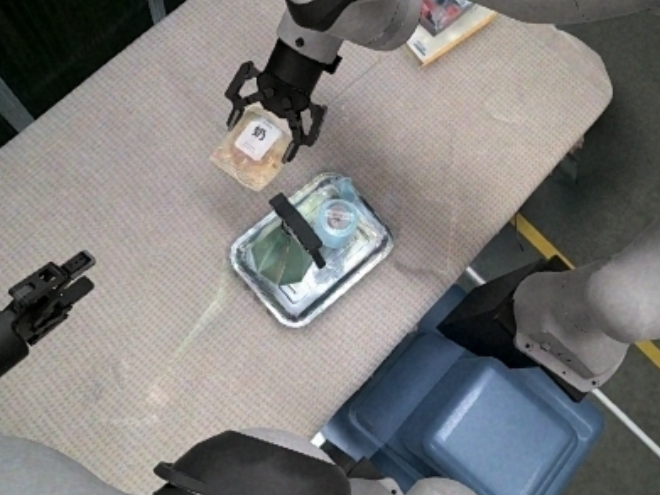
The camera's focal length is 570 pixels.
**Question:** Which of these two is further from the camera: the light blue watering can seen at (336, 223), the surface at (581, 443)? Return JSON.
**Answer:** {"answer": "surface at (581, 443)"}

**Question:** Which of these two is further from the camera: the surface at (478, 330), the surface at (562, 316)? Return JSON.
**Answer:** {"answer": "surface at (478, 330)"}

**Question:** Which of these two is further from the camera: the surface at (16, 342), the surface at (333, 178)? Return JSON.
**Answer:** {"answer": "surface at (333, 178)"}

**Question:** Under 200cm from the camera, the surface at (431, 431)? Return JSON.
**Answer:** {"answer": true}

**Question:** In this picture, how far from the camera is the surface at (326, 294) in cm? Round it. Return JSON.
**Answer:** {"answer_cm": 98}

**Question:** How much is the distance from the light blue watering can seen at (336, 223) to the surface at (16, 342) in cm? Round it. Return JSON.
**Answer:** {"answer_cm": 48}

